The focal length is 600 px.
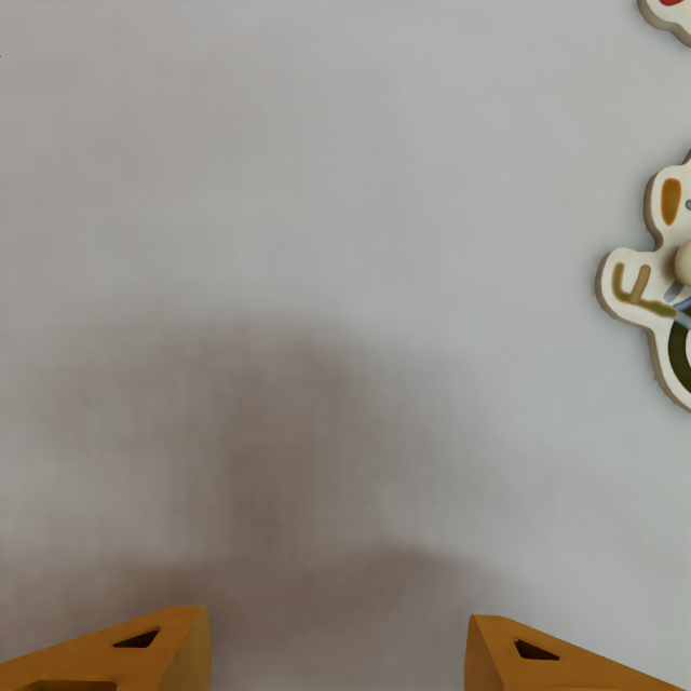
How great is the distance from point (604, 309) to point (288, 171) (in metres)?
0.08

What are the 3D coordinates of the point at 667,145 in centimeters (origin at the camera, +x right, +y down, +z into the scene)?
(7.4, -4.6, 13.8)

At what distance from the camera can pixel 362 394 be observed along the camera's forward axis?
13.5 cm

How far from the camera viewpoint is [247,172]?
138 mm

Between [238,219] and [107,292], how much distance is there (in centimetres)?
3.4

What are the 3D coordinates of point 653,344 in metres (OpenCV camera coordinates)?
(0.069, 0.000, 0.133)

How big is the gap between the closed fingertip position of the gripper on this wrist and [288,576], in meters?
0.05

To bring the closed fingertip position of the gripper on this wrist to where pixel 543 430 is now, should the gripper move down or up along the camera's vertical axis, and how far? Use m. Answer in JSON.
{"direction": "up", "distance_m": 0.023}

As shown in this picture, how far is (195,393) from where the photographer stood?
13.5cm

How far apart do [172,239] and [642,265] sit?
0.11m

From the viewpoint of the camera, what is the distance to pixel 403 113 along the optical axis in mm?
139

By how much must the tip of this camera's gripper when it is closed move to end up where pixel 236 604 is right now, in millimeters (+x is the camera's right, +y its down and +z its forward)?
(-23, 15, 44)

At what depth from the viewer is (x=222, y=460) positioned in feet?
0.44

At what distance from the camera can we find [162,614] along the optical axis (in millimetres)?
81

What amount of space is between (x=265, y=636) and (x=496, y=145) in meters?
0.12

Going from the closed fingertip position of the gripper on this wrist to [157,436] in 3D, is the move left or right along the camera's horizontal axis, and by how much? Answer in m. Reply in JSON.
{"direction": "left", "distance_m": 0.041}

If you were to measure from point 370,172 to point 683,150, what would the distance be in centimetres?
7.3

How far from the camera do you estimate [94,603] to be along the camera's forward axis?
13.2 cm

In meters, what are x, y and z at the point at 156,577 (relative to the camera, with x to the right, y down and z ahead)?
(-0.042, 0.051, 0.133)

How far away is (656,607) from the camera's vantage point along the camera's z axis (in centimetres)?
13.2

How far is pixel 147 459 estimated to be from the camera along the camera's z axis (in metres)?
0.13

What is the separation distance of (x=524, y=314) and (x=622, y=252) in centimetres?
2.5
